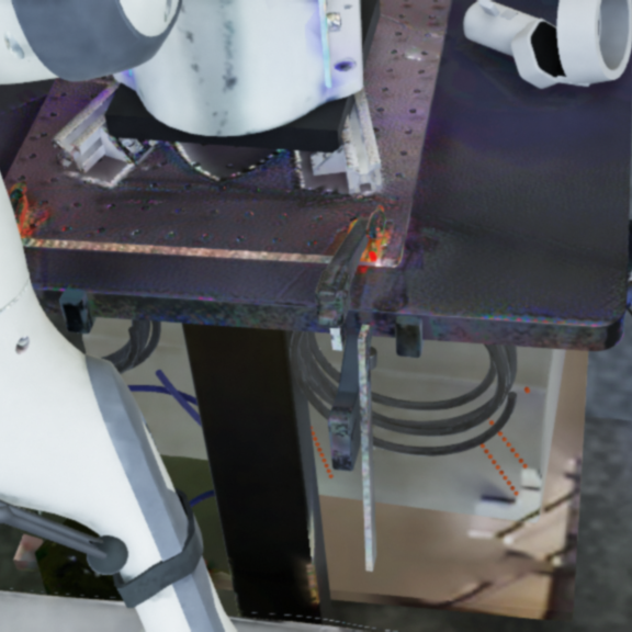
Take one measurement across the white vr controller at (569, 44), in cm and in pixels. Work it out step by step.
Actual size: about 11.7 cm
Opposite edges: (481, 44), (631, 44)
Apparent size = 631 - 481 = 150 px
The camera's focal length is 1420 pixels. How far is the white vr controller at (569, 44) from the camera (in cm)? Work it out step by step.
Depth = focal length * actual size / apparent size = 1420 * 11.7 / 150 = 110.8 cm
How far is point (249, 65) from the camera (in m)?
0.97
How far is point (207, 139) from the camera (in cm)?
102.1
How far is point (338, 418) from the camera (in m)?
0.96
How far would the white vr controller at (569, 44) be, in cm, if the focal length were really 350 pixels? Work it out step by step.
Depth = focal length * actual size / apparent size = 350 * 11.7 / 150 = 27.3 cm
